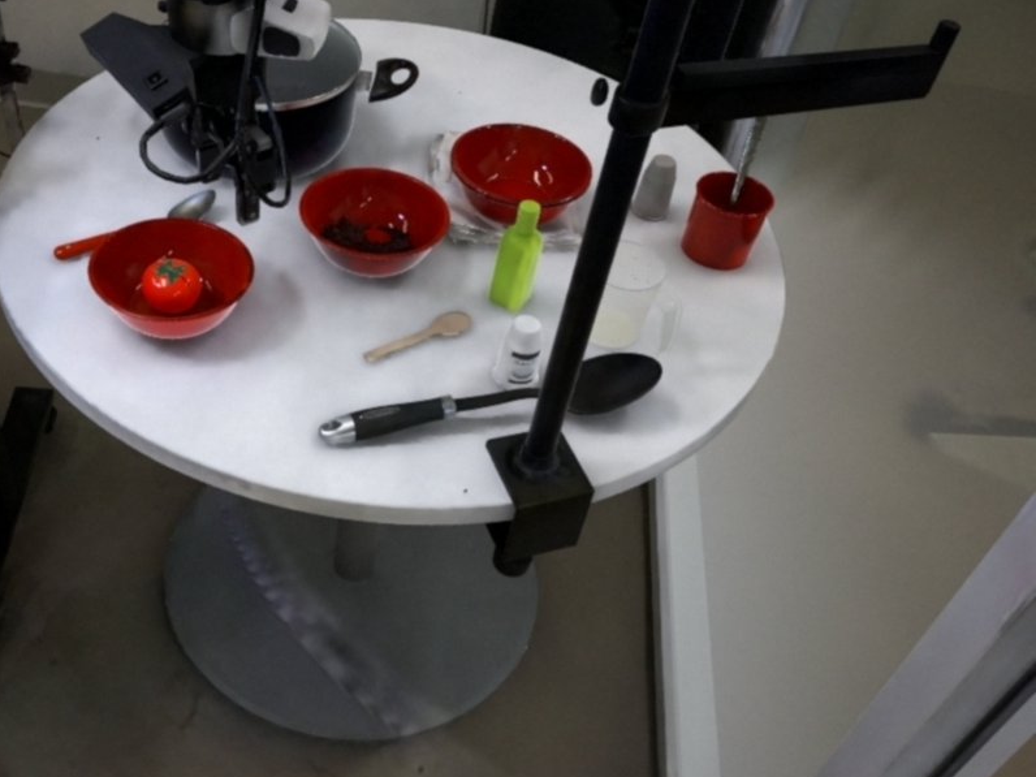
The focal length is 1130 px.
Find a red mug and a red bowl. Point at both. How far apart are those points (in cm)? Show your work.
Red mug: pixel (728, 247), depth ~ 126.0 cm
Red bowl: pixel (529, 172), depth ~ 135.9 cm
Difference across the image ~ 23.4 cm
Depth difference = 135.9 - 126.0 = 9.9 cm
Distance = sqrt(difference across the image**2 + depth difference**2) = sqrt(23.4**2 + 9.9**2) = 25.4 cm
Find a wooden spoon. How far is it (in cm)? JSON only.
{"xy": [457, 318], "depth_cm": 118.5}
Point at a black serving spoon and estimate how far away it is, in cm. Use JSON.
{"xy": [359, 419], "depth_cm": 104.5}
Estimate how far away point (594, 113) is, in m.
1.500
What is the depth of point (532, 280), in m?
1.201
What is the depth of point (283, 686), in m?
1.678
